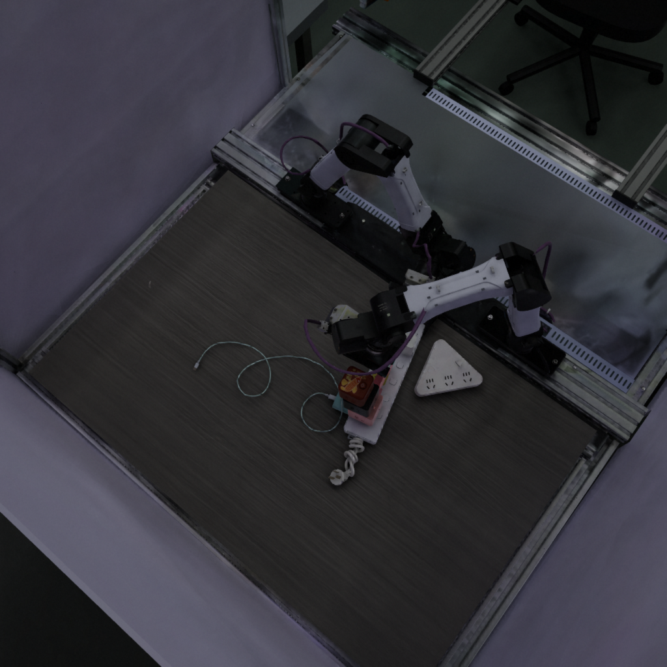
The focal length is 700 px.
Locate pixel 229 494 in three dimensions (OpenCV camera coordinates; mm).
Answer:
(-226, 350, 1526)

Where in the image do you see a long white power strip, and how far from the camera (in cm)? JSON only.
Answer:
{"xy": [397, 378], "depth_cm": 157.4}

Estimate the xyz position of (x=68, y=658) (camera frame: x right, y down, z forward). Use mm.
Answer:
(-800, 981, 2121)

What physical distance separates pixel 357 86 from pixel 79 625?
1.793m

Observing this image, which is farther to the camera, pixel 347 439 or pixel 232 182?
pixel 232 182

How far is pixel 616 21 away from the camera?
7.556 feet

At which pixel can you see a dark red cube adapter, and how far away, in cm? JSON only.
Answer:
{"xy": [357, 393], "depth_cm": 138.2}

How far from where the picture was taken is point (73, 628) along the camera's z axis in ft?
7.052

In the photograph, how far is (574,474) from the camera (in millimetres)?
1530

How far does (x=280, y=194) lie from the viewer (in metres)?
1.787

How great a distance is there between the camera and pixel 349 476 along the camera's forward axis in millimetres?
1531

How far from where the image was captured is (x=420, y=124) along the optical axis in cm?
184.8

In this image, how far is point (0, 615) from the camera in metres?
2.170

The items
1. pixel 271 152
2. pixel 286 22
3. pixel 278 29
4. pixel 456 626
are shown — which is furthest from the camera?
pixel 286 22

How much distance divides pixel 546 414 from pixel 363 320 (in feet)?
1.809

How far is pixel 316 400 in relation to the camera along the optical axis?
159.3 cm

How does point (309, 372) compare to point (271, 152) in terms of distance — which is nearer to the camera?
point (309, 372)

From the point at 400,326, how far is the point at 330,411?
1.415 feet

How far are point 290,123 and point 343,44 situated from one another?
0.296m
